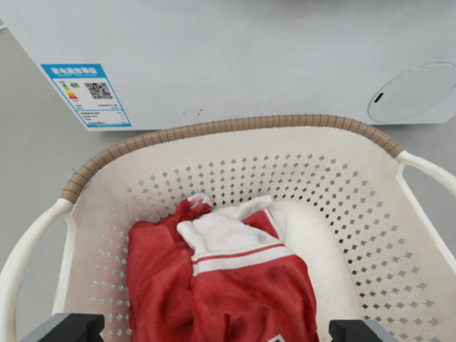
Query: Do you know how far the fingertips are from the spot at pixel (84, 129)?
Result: ~17.1 in
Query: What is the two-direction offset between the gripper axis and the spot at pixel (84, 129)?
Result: 9.4 in to the left; 5.7 in up
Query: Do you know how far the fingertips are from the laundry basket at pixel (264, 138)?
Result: ~7.2 in
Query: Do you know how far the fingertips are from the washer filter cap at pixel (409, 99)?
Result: ~16.1 in
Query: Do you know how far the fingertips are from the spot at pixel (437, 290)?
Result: ~7.9 in
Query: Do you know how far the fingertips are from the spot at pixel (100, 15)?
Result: ~11.0 in
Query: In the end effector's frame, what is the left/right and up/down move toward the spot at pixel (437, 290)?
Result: 6.7 in to the right; 1.3 in down
